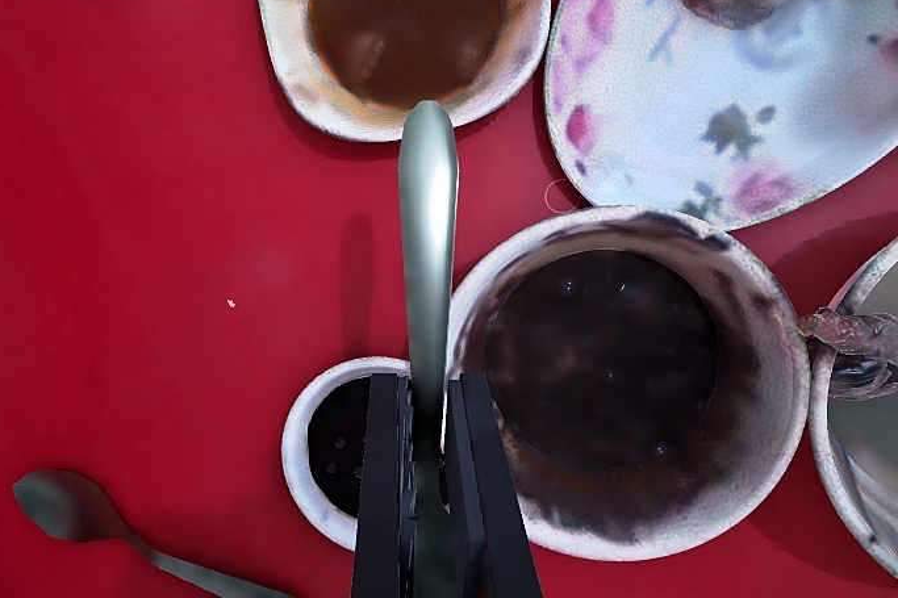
How far sideways must you move the gripper to be aligned with the dark grey spoon at (40,490) (inches)? Format: JSON Count right as positive.
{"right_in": -7.4}
Distance the end effector must still advance to draw even with the dark grey spoon at (40,490) (inches)? Format: JSON
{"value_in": 2.9}
tell me up or down in the wrist image to point at the dark grey spoon at (40,490)
Format: JSON
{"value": "down"}
